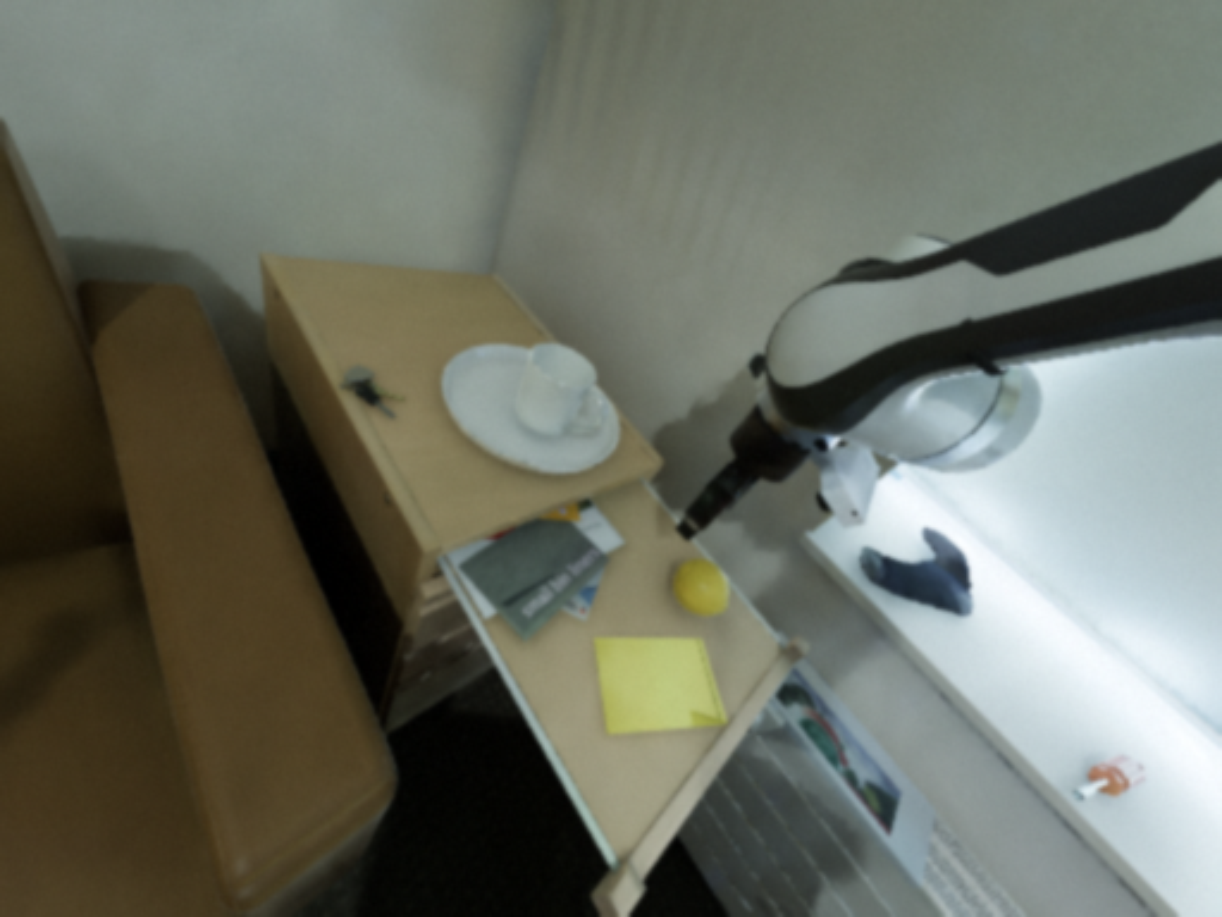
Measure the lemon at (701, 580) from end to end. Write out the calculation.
Physical size: about 6.7 cm
Opposite edges: (701, 558), (701, 615)
Apparent size = 615 - 558 = 57 px
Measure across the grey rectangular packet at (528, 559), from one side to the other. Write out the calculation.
Physical size: about 10.7 cm
Opposite edges: (505, 535), (568, 601)
Apparent size = sqrt((568 - 505)^2 + (601 - 535)^2) = 91 px
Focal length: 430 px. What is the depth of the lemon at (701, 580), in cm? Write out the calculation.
Depth = focal length * physical size / apparent size = 430 * 6.7 / 57 = 50.5 cm
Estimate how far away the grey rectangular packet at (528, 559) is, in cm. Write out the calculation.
Depth = focal length * physical size / apparent size = 430 * 10.7 / 91 = 50.6 cm
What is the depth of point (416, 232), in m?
0.905
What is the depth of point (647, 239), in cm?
74.0
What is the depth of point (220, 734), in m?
0.301
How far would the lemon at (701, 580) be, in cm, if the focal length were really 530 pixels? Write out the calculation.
Depth = focal length * physical size / apparent size = 530 * 6.7 / 57 = 62.3 cm
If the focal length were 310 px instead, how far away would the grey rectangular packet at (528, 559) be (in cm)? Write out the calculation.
Depth = focal length * physical size / apparent size = 310 * 10.7 / 91 = 36.5 cm
